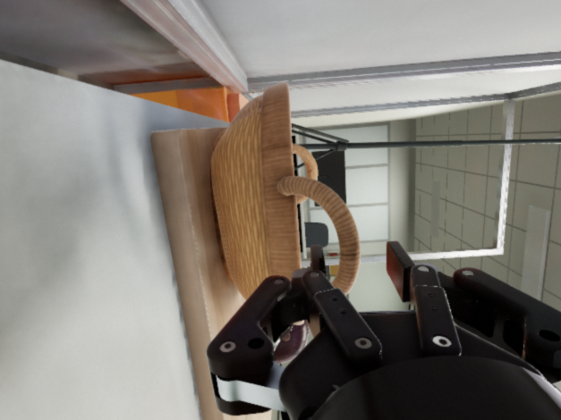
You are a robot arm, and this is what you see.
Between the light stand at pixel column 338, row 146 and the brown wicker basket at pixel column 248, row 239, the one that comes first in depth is the brown wicker basket.
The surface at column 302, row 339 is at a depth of 44cm.
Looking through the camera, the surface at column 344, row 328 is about 11cm away.
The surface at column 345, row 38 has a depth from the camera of 78cm.
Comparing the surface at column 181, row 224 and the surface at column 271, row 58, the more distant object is the surface at column 271, row 58.
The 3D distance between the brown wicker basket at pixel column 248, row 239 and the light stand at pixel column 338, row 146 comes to 104cm.
